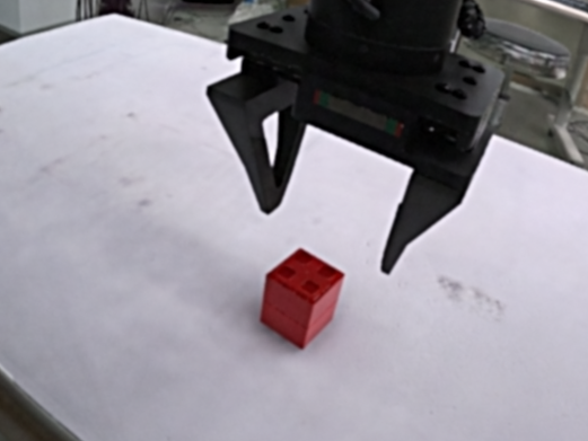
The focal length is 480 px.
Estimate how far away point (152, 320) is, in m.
0.252
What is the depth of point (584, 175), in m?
0.495
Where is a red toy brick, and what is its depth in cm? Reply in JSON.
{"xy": [270, 318], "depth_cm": 25.7}
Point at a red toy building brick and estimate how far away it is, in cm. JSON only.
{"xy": [307, 298], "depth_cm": 23.4}
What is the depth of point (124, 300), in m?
0.260
